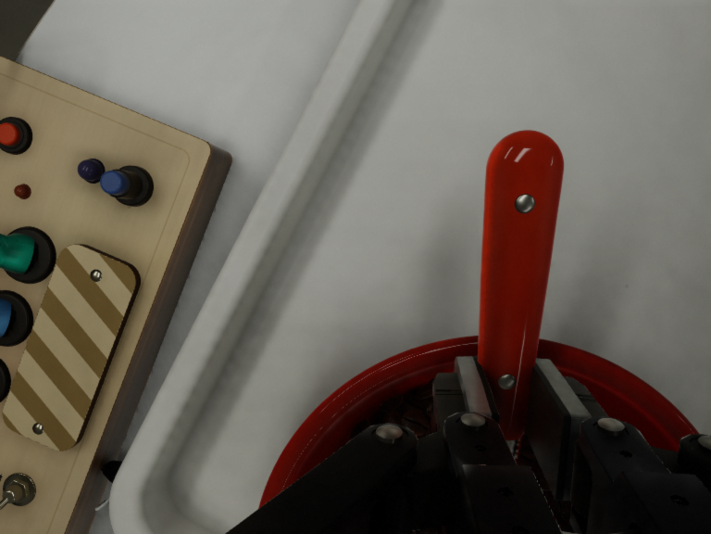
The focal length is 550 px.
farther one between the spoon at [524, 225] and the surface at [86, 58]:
The surface at [86, 58]
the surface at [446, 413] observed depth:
14 centimeters
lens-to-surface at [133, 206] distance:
22 centimeters
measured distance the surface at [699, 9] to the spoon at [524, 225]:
16 centimeters
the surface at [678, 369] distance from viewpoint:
23 centimeters
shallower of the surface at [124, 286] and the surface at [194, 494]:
The surface at [124, 286]
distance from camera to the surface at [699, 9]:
22 centimeters
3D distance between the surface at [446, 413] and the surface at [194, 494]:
16 centimeters
